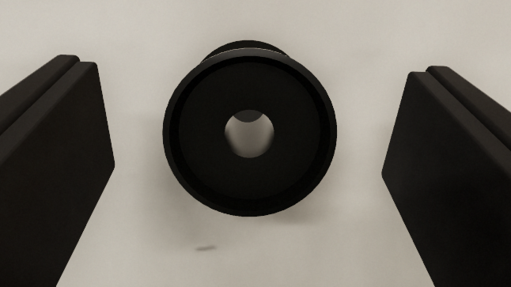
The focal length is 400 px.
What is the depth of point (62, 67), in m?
0.06
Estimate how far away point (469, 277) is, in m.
0.05
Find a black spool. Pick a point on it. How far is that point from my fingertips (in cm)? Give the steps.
Where the fingertips would meet: pixel (250, 122), depth ≈ 7.5 cm
Black spool: pixel (199, 161), depth ≈ 7.5 cm
Forward = object depth - fingertip depth = 7.5 - 7.5 = 0.0 cm
Right of the fingertips ≈ -1.0 cm
Down from the fingertips ≈ 0.7 cm
Distance = √(forward² + right² + down²) = √(0.0² + (-1.0)² + 0.7²) = 1.2 cm
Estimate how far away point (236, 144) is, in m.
0.08
